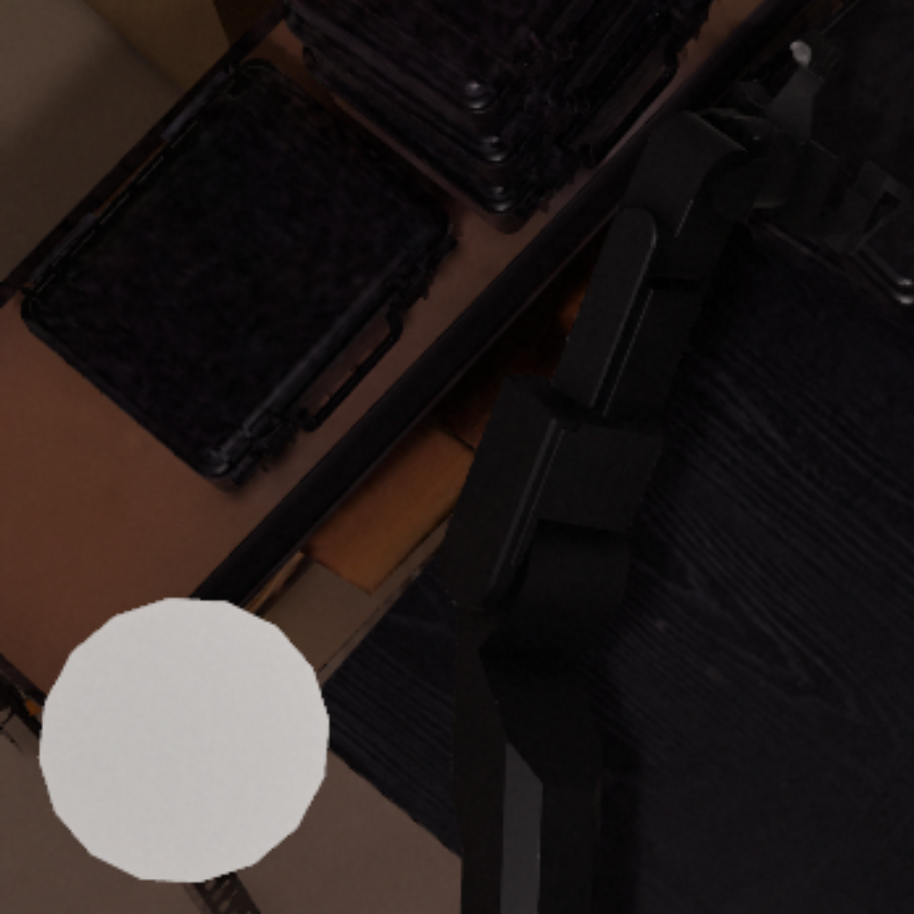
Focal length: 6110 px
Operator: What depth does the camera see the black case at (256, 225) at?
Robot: 457 cm
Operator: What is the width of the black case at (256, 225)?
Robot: 27 cm
